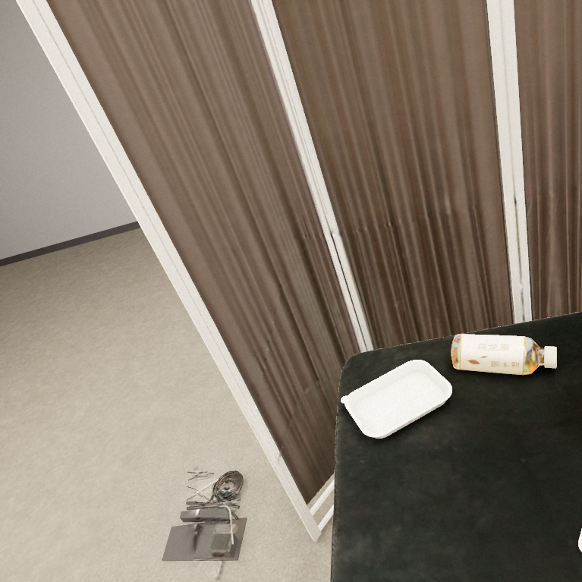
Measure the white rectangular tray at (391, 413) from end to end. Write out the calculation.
Actual size ≈ 19.2 cm
Opposite edges: (355, 421), (441, 375)
Apparent size = √((441 − 355)² + (421 − 375)²) = 98 px
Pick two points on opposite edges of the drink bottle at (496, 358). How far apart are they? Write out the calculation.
Actual size ≈ 7.0 cm
Opposite edges: (496, 372), (498, 335)
Apparent size = √((498 − 496)² + (372 − 335)²) = 37 px
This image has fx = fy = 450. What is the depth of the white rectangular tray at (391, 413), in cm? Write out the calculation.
Depth = focal length × actual size ÷ apparent size = 450 × 19.2 ÷ 98 = 88.2 cm
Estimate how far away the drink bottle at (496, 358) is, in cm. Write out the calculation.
Depth = focal length × actual size ÷ apparent size = 450 × 7.0 ÷ 37 = 85.1 cm
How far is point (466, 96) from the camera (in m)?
1.149
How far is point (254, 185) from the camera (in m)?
1.083
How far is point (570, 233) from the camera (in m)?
1.369
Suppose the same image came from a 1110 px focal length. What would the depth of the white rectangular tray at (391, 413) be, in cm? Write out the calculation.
Depth = focal length × actual size ÷ apparent size = 1110 × 19.2 ÷ 98 = 217.5 cm
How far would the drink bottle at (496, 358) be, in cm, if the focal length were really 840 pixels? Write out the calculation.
Depth = focal length × actual size ÷ apparent size = 840 × 7.0 ÷ 37 = 158.9 cm
